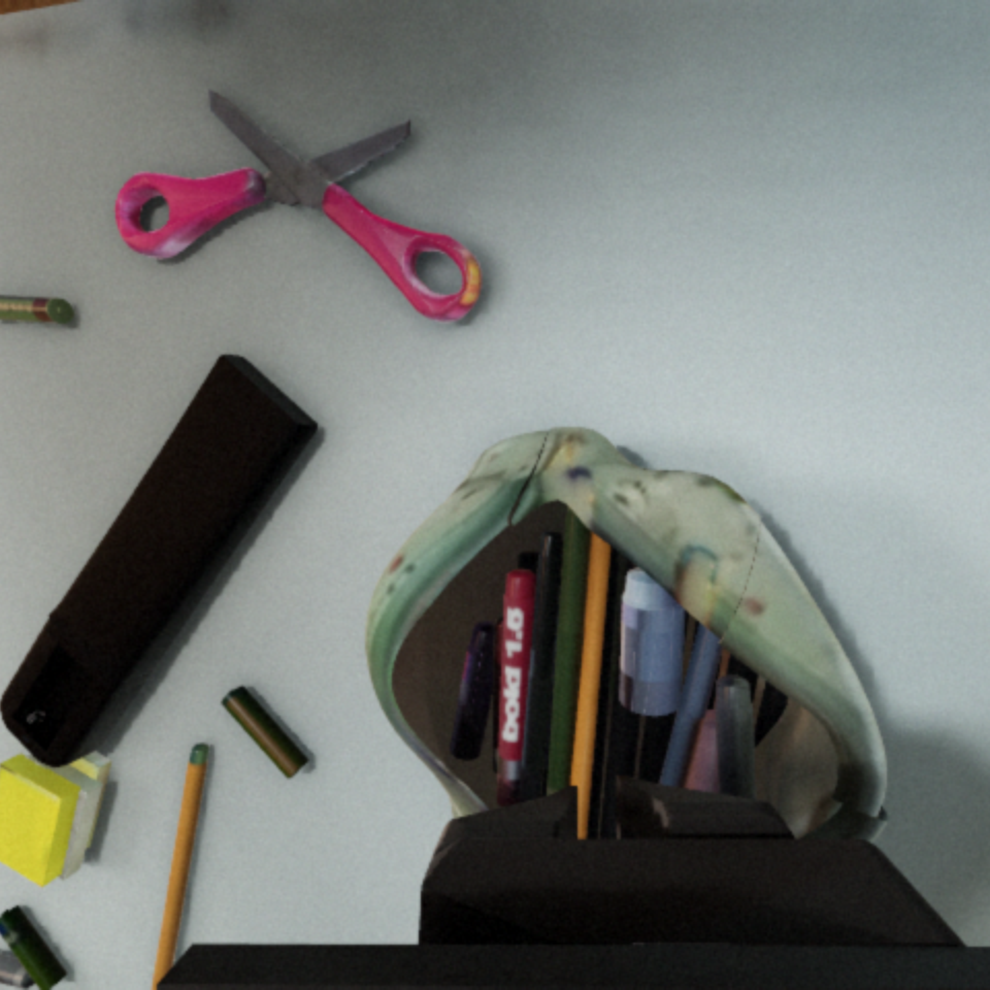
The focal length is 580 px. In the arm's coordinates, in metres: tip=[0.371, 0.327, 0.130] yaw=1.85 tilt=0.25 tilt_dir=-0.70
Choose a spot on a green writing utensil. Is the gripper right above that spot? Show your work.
Green writing utensil: at (559, 772)
Where the gripper would land: (616, 733)
Error right in the picture ≈ -0.016 m
Error up in the picture ≈ -0.006 m
Picture right, in the arm's axes = (cos(yaw), sin(yaw)) = (cos(1.85), sin(1.85)) = (-0.276, 0.961)
Picture up, in the arm's axes = (-sin(yaw), cos(yaw)) = (-0.961, -0.276)
Move = error right × picture right + error up × picture up = -0.016 × (-0.276, 0.961) + (-0.006) × (-0.961, -0.276) = (0.010, -0.014) m
Goal = tip + move = (0.371, 0.327) + (0.010, -0.014) = (0.381, 0.313) m
Length of the move = √(0.010² + (-0.014)²) = 0.017 m
Lined up (within 0.02 m)? 0.017 < 0.02, so yes
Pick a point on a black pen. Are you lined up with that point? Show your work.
Black pen: at (539, 735)
Where the gripper would land: (616, 733)
Error right in the picture ≈ -0.023 m
Error up in the picture ≈ 0.007 m
Picture right, in the arm's axes = (cos(yaw), sin(yaw)) = (cos(1.85), sin(1.85)) = (-0.276, 0.961)
Picture up, in the arm's axes = (-sin(yaw), cos(yaw)) = (-0.961, -0.276)
Move = error right × picture right + error up × picture up = -0.023 × (-0.276, 0.961) + 0.007 × (-0.961, -0.276) = (0.000, -0.024) m
Goal = tip + move = (0.371, 0.327) + (0.000, -0.024) = (0.371, 0.303) m
Length of the move = √(0.000² + (-0.024)²) = 0.024 m
Lined up (within 0.02 m)? 0.024 ≥ 0.02, so no
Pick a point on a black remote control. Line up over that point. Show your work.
Black remote control: at (229, 419)
Where the gripper would land: (616, 733)
Error right in the picture ≈ -0.151 m
Error up in the picture ≈ 0.109 m
Picture right, in the arm's axes = (cos(yaw), sin(yaw)) = (cos(1.85), sin(1.85)) = (-0.276, 0.961)
Picture up, in the arm's axes = (-sin(yaw), cos(yaw)) = (-0.961, -0.276)
Move = error right × picture right + error up × picture up = -0.151 × (-0.276, 0.961) + 0.109 × (-0.961, -0.276) = (-0.063, -0.175) m
Goal = tip + move = (0.371, 0.327) + (-0.063, -0.175) = (0.308, 0.152) m
Length of the move = √((-0.063)² + (-0.175)²) = 0.186 m
Lined up before the move (within 0.02 m)? 0.186 ≥ 0.02, so no
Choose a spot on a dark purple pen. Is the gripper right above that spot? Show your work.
Dark purple pen: at (477, 704)
Where the gripper would land: (616, 733)
Error right in the picture ≈ -0.047 m
Error up in the picture ≈ 0.011 m
Picture right, in the arm's axes = (cos(yaw), sin(yaw)) = (cos(1.85), sin(1.85)) = (-0.276, 0.961)
Picture up, in the arm's axes = (-sin(yaw), cos(yaw)) = (-0.961, -0.276)
Move = error right × picture right + error up × picture up = -0.047 × (-0.276, 0.961) + 0.011 × (-0.961, -0.276) = (0.002, -0.048) m
Goal = tip + move = (0.371, 0.327) + (0.002, -0.048) = (0.373, 0.279) m
Length of the move = √(0.002² + (-0.048)²) = 0.048 m
Lined up (within 0.02 m)? 0.048 ≥ 0.02, so no
